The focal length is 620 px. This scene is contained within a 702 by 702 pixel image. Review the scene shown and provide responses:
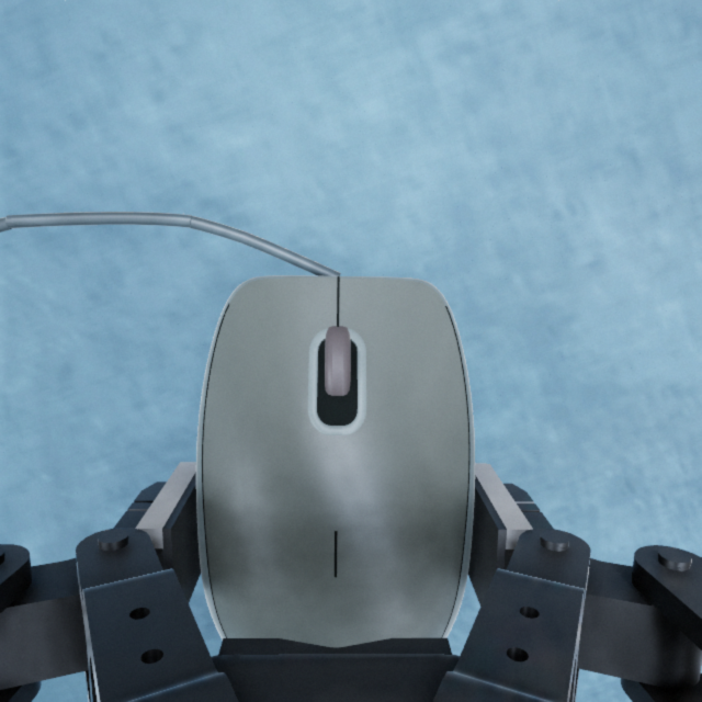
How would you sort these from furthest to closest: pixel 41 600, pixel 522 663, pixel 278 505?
1. pixel 278 505
2. pixel 41 600
3. pixel 522 663

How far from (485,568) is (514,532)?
14mm

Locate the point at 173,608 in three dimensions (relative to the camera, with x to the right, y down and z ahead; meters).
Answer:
(-0.023, 0.033, 0.080)

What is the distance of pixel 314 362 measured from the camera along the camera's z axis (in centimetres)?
12.6

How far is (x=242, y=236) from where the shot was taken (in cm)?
13.3

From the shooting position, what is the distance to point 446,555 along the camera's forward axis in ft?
0.417

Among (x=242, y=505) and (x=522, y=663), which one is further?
(x=242, y=505)

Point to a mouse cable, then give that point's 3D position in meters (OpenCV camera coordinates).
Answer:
(246, 236), at (-0.023, -0.025, 0.133)

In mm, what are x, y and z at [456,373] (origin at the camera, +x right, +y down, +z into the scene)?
(23, 5, 132)

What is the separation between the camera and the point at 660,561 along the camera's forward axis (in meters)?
0.102

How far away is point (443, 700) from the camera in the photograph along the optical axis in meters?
0.061

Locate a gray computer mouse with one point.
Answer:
(362, 512)

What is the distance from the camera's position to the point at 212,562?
128 mm

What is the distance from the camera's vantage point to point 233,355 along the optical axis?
13.0 cm

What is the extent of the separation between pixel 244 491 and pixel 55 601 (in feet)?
0.124

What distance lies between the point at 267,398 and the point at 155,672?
0.207 ft

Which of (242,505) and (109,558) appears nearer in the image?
(109,558)

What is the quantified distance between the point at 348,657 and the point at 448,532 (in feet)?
0.167

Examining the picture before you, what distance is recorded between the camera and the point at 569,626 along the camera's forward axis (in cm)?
7.7
